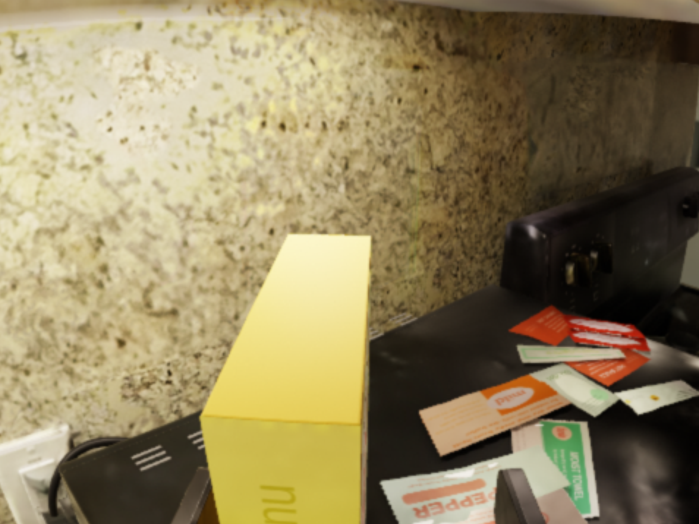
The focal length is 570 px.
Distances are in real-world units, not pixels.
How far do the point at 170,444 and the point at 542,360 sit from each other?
29.7 centimetres

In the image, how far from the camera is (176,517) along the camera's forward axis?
0.138m

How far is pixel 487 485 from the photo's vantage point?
0.312 m

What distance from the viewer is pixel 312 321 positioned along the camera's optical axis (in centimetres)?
16.8

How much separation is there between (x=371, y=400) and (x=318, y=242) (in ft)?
0.668

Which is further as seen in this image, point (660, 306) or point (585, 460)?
point (660, 306)

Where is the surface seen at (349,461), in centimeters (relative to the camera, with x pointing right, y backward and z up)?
(0.0, -12.5, -4.6)

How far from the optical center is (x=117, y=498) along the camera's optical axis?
0.980 feet

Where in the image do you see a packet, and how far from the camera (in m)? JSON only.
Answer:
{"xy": [575, 461], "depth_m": 0.329}

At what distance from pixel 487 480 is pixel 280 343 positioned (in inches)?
8.60

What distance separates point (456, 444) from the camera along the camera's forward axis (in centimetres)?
35.1

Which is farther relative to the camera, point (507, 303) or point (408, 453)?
point (507, 303)

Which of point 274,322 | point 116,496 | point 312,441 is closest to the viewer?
point 312,441

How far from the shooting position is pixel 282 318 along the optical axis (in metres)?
0.170

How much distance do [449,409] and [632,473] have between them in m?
0.137

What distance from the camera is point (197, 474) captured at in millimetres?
159

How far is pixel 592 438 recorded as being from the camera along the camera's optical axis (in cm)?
35.4

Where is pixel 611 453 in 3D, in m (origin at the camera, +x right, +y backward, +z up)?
(0.174, -0.337, -0.129)
